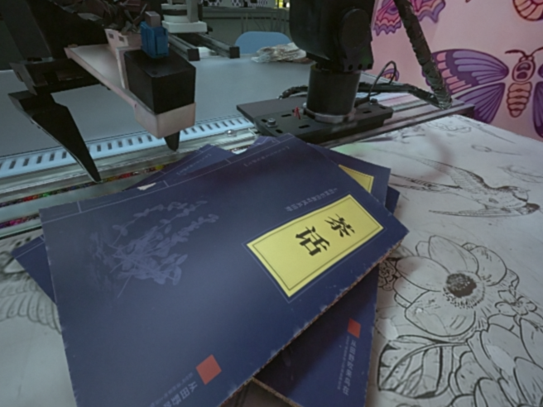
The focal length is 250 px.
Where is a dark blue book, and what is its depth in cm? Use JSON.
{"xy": [186, 340], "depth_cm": 9.3}
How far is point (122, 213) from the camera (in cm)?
14.5
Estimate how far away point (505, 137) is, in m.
0.35
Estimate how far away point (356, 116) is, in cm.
34.1
